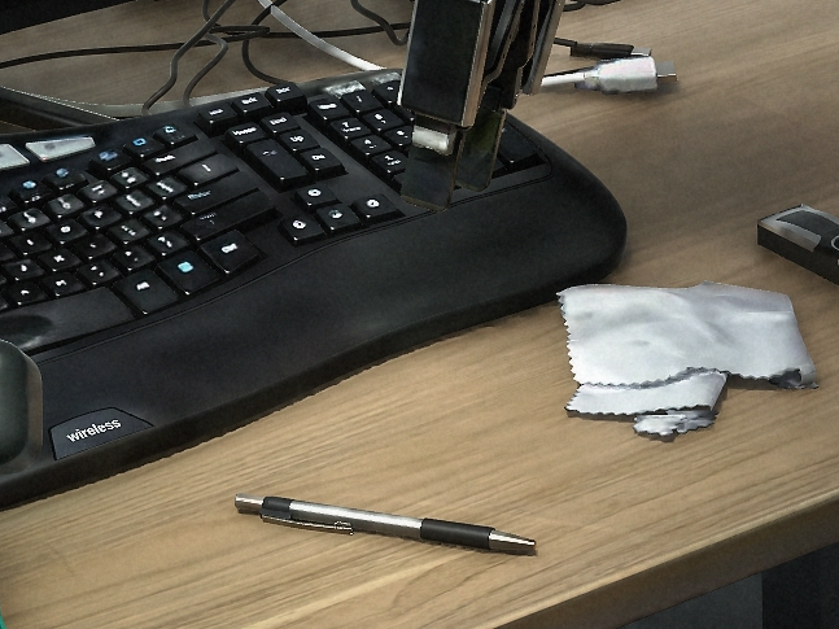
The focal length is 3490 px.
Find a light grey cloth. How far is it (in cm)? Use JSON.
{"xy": [686, 340], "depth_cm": 155.6}
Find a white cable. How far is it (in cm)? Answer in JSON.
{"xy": [625, 81], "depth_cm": 183.6}
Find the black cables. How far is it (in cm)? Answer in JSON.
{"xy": [213, 27], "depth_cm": 193.3}
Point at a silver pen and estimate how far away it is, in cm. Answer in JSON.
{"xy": [276, 509], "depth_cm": 144.8}
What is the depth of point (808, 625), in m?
2.314
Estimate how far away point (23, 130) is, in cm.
184.7
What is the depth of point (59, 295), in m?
1.566
